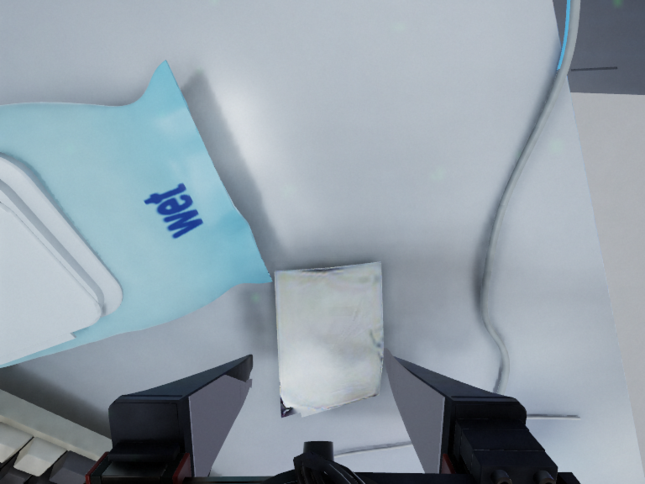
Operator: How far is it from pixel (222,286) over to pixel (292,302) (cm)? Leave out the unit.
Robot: 4.9
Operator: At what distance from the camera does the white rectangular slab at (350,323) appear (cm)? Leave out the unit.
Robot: 18.5
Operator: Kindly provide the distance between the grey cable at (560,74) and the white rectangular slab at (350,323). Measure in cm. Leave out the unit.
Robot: 17.4
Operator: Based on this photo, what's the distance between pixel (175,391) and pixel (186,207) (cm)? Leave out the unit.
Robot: 8.0
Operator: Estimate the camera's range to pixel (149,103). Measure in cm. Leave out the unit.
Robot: 11.7
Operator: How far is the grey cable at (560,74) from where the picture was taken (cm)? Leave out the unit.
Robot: 13.5
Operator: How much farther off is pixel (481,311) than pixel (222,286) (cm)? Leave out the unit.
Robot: 4.2
